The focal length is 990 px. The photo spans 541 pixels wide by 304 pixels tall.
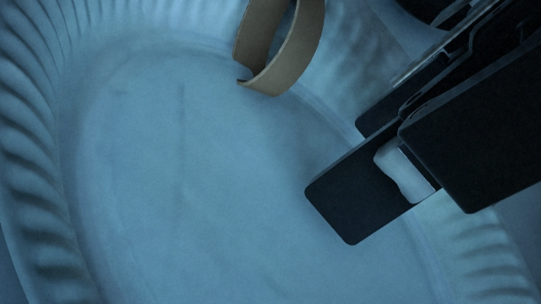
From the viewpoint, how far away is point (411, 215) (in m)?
0.346

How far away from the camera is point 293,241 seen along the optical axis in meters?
0.284

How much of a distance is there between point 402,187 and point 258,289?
4.6cm

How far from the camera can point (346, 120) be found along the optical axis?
350 millimetres

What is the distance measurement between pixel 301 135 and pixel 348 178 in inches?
1.91

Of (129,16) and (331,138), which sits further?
(331,138)

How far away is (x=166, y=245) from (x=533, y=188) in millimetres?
244

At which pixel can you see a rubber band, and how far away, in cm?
[245, 48], 32.2 cm

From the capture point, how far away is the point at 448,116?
0.225 m

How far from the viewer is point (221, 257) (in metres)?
0.257

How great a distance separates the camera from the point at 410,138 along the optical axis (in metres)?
0.234

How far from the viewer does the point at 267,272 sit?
26.7 centimetres

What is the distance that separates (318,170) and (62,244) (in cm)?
12.9

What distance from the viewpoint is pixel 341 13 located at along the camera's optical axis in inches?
13.69

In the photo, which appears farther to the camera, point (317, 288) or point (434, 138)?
point (317, 288)

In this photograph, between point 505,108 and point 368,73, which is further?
point 368,73

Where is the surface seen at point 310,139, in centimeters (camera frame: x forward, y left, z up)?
(32.2, -1.3, 0.4)

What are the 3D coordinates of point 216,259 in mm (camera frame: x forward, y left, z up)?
(255, 14, -28)
